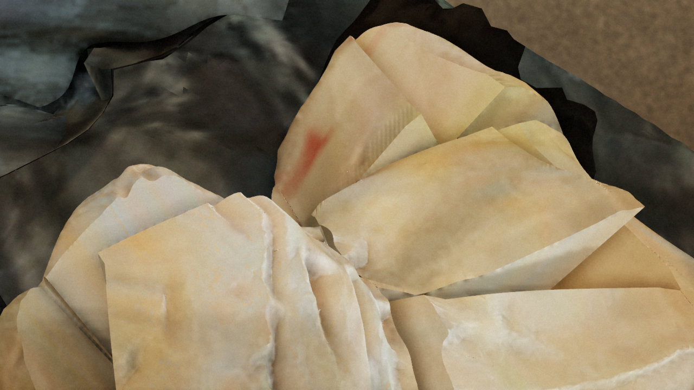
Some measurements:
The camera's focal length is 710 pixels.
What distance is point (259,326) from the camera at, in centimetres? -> About 15.1 centimetres from the camera.
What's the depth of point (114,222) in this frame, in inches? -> I'd estimate 7.5 inches.
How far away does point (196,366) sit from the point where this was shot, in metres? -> 0.145 metres from the camera.
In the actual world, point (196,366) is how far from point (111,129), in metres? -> Close to 0.201 metres.
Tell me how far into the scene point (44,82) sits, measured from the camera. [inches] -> The camera is 10.4 inches from point (44,82).
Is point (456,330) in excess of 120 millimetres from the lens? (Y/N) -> Y.
